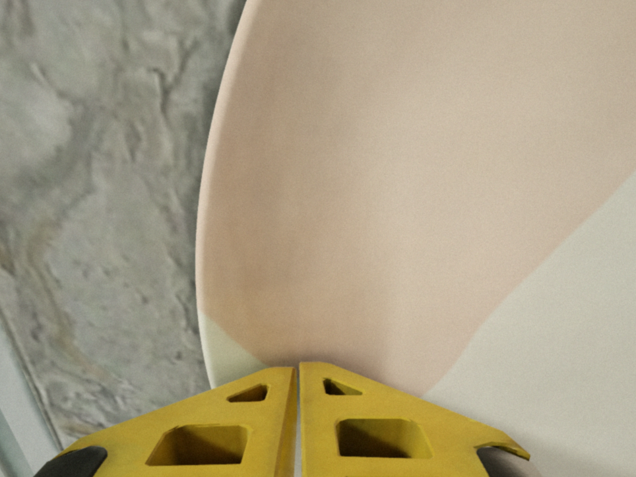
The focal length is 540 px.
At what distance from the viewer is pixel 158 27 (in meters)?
0.068

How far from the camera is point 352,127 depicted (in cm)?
6.9

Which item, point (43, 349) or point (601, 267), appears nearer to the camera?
point (601, 267)

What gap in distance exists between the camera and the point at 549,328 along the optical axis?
8.3 cm

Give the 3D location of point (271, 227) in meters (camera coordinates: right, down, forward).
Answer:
(-0.007, -0.001, 0.077)

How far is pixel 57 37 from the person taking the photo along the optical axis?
0.070 metres

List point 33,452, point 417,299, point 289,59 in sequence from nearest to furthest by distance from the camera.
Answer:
1. point 289,59
2. point 417,299
3. point 33,452

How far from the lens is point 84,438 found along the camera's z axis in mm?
66

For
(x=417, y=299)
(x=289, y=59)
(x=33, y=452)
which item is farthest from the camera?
(x=33, y=452)

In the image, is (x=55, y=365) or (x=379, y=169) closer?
(x=379, y=169)

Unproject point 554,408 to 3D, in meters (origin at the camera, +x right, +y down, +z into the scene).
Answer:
(0.040, 0.029, 0.092)

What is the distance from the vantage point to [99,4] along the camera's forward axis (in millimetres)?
67

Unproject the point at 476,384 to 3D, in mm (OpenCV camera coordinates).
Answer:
(27, 25, 92)

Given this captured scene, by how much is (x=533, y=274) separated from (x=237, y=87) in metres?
0.049

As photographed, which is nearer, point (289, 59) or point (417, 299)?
point (289, 59)

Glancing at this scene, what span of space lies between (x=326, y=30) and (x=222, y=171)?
0.072 ft

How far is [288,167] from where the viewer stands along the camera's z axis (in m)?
0.071

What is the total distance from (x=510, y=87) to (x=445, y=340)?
0.042 m

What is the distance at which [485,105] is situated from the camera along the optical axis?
0.218 feet

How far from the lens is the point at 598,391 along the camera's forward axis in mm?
88

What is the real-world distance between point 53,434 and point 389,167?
95 mm

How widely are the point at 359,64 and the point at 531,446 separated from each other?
0.075 meters

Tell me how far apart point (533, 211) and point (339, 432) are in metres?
0.039
